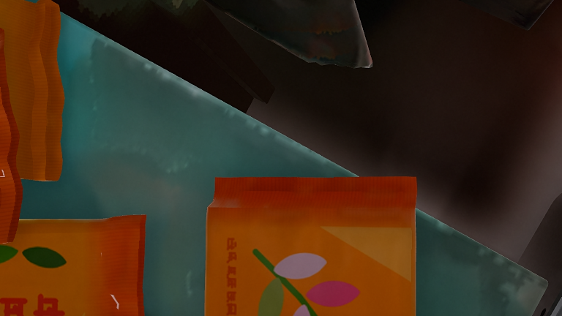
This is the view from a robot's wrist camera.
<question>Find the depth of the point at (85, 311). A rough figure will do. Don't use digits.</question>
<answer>eighteen centimetres</answer>
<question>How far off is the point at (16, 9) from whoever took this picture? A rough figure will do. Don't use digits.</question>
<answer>twenty-one centimetres</answer>
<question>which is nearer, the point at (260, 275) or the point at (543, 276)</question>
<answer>the point at (260, 275)</answer>
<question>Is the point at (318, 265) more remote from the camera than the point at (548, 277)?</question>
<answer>no</answer>
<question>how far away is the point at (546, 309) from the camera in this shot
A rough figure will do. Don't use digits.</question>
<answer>fifty-three centimetres</answer>
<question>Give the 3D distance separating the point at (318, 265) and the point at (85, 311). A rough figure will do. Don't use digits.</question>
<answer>seven centimetres</answer>
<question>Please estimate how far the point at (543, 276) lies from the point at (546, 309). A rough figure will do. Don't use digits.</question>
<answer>six centimetres</answer>
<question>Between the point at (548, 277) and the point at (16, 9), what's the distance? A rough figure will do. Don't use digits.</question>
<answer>fifty-three centimetres</answer>
